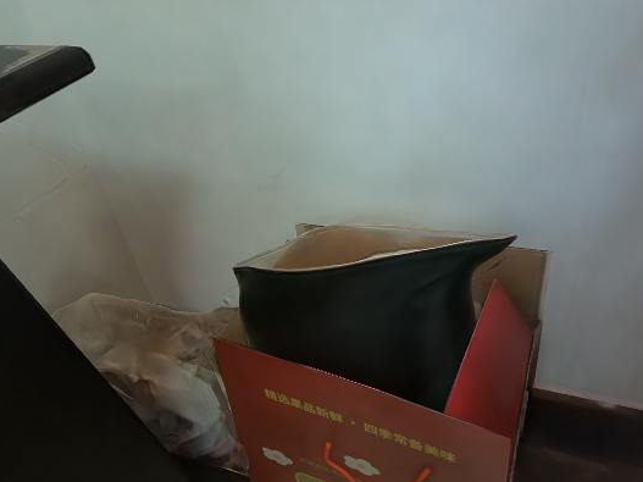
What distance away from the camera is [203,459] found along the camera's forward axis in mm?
750

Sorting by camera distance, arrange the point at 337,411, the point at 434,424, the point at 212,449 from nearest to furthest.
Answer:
the point at 434,424
the point at 337,411
the point at 212,449

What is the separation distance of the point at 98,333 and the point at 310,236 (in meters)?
0.297

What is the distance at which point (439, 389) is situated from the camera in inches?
21.13

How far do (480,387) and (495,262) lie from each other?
15.6 cm

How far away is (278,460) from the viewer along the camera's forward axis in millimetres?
622

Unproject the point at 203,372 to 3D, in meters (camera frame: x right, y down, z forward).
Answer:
(-0.149, 0.167, 0.699)

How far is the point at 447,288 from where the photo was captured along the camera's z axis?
53.3 cm

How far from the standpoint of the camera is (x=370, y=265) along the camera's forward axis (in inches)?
20.53

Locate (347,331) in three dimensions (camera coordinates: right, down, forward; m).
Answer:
(0.025, 0.088, 0.532)

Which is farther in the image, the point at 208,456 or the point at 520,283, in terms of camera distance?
the point at 208,456

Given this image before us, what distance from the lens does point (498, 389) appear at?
53.3cm

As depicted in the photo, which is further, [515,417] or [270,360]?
[515,417]

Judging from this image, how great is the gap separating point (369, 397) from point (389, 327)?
79mm

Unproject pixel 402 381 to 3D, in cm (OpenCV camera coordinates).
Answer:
(7.8, 13.6, 52.9)

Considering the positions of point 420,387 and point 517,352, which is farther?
point 517,352

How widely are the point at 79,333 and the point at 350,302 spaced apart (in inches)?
14.60

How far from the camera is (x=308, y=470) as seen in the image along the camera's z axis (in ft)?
1.981

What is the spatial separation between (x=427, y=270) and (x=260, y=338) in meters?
0.188

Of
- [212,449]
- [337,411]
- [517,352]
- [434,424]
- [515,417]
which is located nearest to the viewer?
[434,424]

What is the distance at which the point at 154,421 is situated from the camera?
74.2 centimetres

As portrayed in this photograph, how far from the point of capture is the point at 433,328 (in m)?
0.534

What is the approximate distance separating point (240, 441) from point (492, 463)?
30.7 cm
